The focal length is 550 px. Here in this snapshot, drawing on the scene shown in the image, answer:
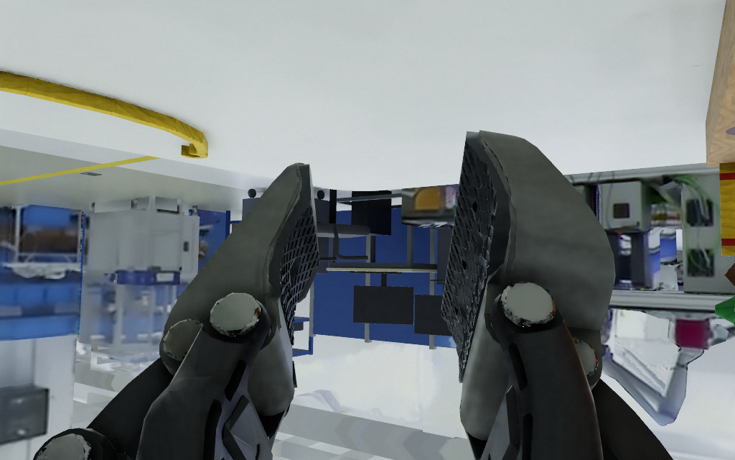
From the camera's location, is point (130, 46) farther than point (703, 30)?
Yes

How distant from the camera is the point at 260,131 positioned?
0.38 meters

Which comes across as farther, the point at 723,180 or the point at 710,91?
the point at 723,180

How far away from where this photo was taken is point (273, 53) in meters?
0.24

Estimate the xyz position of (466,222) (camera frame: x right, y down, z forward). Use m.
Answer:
(0.020, -0.002, 0.108)

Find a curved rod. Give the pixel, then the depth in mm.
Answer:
(21, 85), 268 mm

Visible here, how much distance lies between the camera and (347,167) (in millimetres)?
514

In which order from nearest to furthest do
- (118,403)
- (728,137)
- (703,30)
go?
1. (118,403)
2. (703,30)
3. (728,137)

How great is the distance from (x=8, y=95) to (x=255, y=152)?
0.599 ft

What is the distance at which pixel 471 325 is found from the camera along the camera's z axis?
4.34 inches

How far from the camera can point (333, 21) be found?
204 mm

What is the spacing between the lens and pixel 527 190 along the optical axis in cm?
8.8

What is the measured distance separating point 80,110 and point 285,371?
297 mm

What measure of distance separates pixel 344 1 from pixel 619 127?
23.7 cm

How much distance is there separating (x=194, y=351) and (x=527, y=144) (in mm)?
66

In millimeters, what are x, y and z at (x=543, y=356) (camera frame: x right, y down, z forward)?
(24, 17, 74)

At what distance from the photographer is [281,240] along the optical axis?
107mm

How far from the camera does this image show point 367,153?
44.7 centimetres
